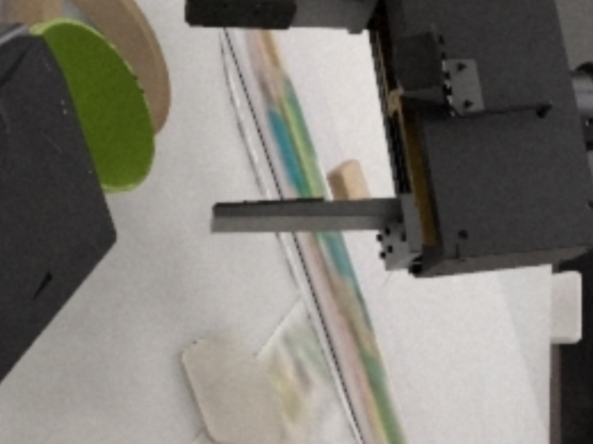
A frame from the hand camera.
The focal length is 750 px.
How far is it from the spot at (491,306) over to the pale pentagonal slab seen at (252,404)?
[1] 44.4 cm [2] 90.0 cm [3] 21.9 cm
2
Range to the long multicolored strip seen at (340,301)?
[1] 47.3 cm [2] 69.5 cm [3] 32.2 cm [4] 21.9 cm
2
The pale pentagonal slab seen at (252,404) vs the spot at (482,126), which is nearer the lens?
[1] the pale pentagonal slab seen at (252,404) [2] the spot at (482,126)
2
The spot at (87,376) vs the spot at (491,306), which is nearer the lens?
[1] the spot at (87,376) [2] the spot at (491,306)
1
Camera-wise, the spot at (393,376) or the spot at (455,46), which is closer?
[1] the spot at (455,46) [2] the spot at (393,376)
1
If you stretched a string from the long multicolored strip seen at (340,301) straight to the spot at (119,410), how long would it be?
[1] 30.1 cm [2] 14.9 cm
1
